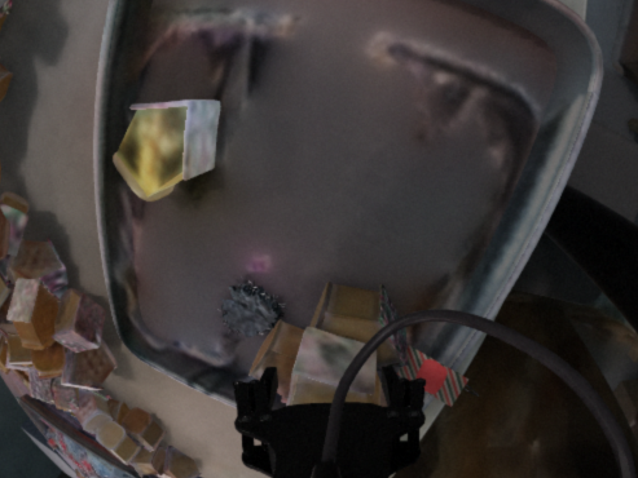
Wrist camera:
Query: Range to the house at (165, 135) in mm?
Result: 193 mm
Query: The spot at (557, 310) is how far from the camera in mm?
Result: 946 mm
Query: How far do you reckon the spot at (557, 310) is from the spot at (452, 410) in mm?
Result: 709 mm
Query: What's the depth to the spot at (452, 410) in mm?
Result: 579 mm
